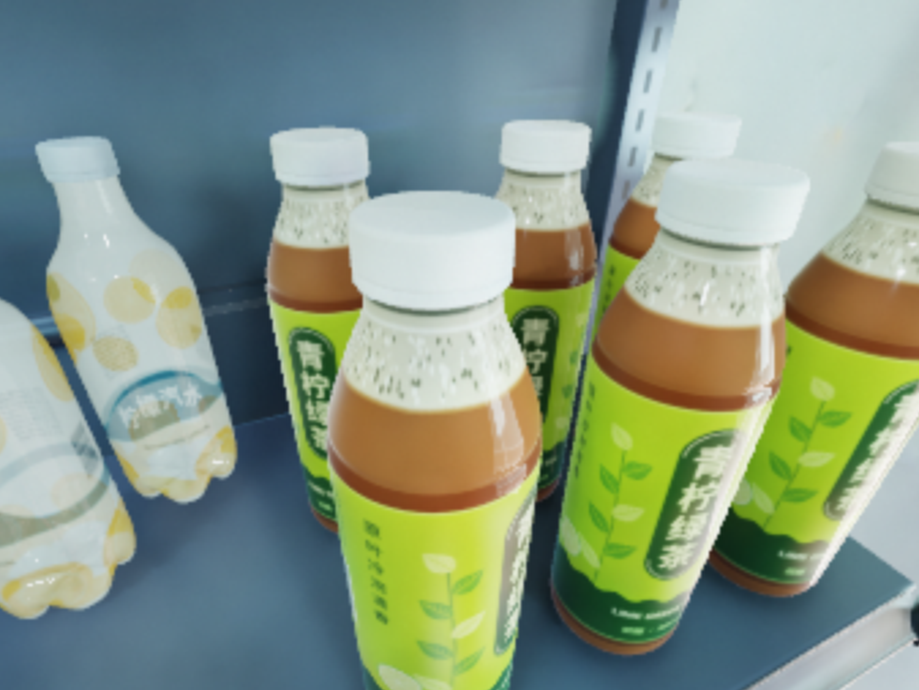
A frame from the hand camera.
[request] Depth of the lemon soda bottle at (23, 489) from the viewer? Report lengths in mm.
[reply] 217
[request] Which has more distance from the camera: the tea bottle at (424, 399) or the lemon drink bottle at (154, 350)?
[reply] lemon drink bottle
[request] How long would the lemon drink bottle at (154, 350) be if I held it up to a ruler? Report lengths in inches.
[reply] 7.6
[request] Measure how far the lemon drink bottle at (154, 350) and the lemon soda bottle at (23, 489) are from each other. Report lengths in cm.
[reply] 8.3
